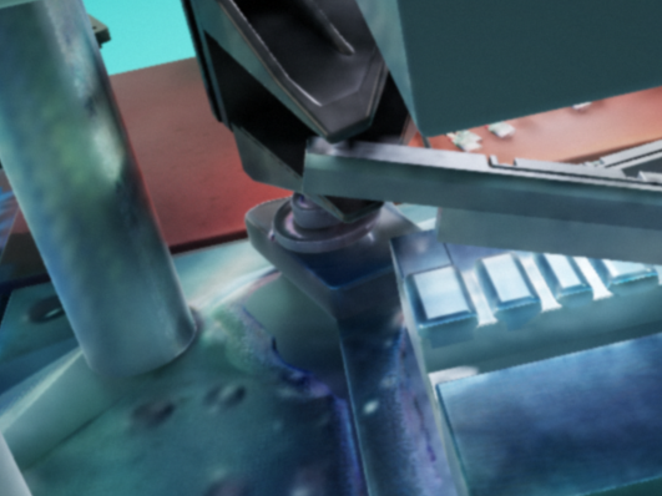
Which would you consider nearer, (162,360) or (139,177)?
(139,177)

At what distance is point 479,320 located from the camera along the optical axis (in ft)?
0.91

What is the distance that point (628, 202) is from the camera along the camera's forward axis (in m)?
0.25

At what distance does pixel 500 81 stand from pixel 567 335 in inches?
5.26

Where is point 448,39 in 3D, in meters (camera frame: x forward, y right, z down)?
(0.160, 0.019, -0.035)

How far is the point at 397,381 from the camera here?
1.011ft

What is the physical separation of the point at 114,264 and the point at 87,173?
0.04 meters

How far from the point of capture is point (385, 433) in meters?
0.29

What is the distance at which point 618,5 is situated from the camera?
160 millimetres

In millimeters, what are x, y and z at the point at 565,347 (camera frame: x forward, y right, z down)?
(278, 68, 29)

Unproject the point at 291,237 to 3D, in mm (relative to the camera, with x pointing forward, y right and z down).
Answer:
(358, -15, -4)

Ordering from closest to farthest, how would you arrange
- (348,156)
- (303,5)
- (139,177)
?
(348,156) < (303,5) < (139,177)

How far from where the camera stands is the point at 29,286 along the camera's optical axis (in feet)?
1.46

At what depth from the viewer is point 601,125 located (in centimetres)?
46.2

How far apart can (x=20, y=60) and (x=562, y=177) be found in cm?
16.9

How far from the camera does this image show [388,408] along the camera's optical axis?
0.30 m

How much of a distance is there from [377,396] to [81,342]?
4.96 inches

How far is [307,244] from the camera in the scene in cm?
35.4

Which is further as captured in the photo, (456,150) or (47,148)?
(456,150)

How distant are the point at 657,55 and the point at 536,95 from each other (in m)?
0.02

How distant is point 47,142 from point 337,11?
104 millimetres

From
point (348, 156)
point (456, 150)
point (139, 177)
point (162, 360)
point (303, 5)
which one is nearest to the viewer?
point (348, 156)

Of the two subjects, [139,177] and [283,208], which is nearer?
[139,177]
